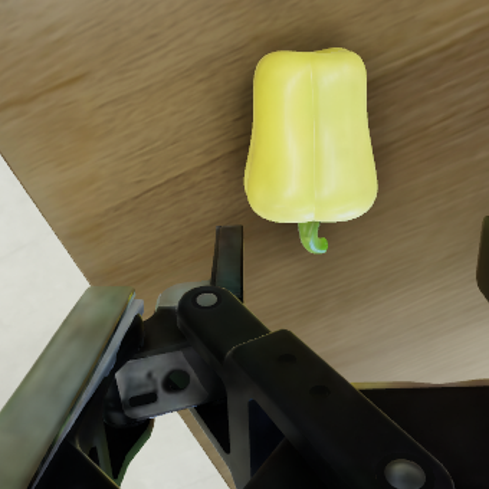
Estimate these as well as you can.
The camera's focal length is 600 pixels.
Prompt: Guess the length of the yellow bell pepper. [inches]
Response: 2.8 inches end to end.

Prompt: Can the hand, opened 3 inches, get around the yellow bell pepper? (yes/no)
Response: Yes.

